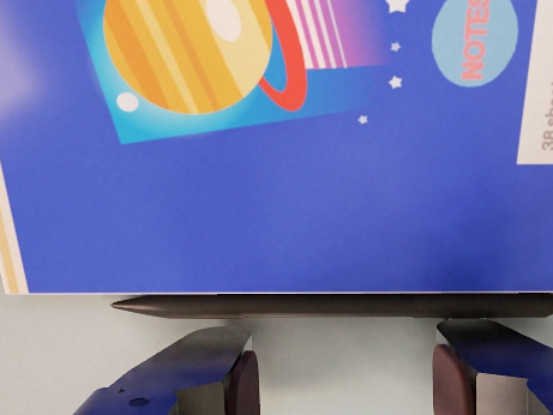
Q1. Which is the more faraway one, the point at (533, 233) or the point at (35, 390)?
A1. point at (35, 390)

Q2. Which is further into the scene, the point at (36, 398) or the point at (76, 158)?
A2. point at (36, 398)

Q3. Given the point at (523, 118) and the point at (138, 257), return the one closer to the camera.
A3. point at (523, 118)

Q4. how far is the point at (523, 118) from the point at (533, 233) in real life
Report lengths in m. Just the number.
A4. 0.037

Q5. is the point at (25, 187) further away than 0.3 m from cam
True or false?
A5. false

